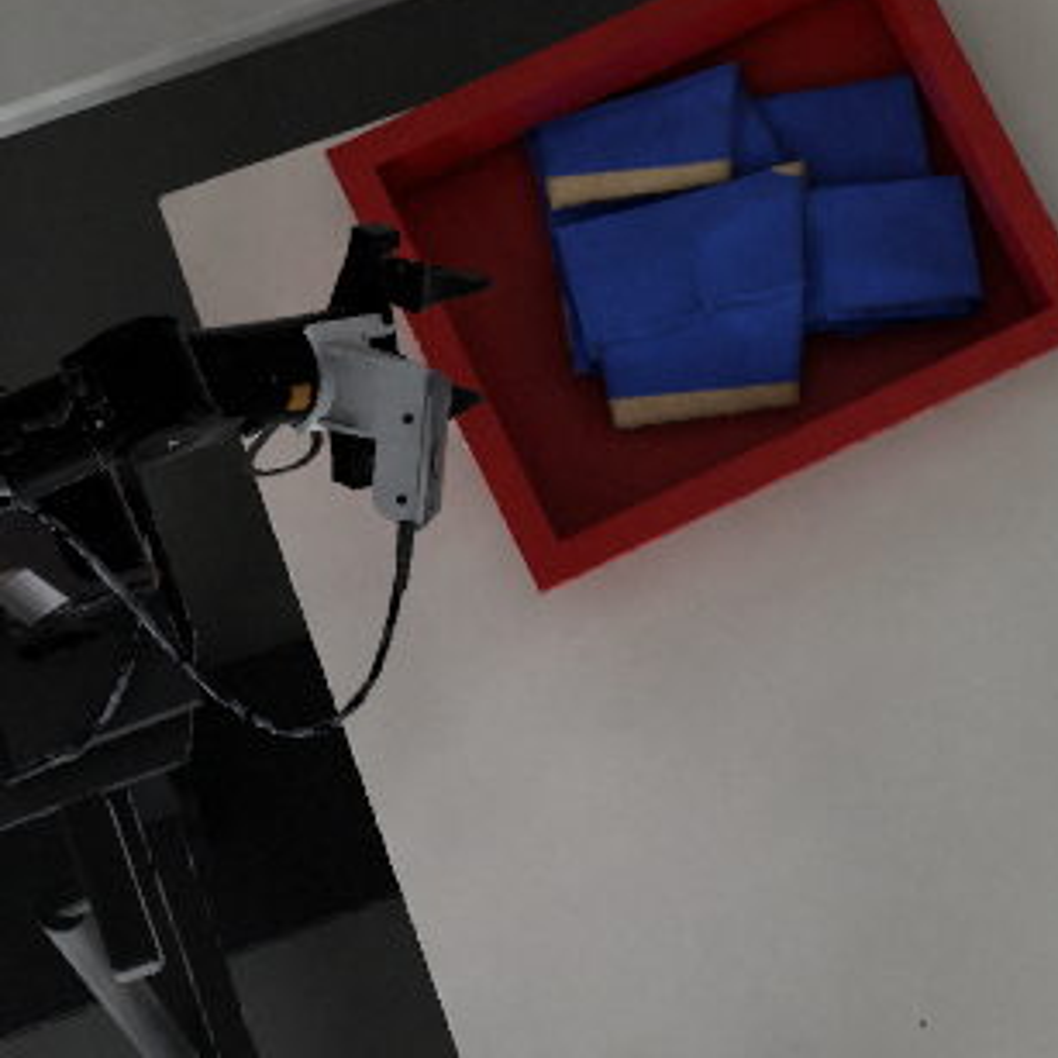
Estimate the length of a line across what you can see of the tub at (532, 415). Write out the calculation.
True size ≈ 29.6 cm
Opposite edges: (609, 19), (821, 461)
Apparent size = sqrt((821 - 609)^2 + (461 - 19)^2) = 490 px
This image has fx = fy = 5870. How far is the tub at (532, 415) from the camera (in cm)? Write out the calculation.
Depth = focal length * true size / apparent size = 5870 * 29.6 / 490 = 354.6 cm
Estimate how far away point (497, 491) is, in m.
3.387
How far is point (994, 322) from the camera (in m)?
3.496
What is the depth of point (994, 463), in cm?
347.6
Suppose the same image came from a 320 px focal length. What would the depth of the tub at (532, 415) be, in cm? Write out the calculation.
Depth = focal length * true size / apparent size = 320 * 29.6 / 490 = 19.3 cm
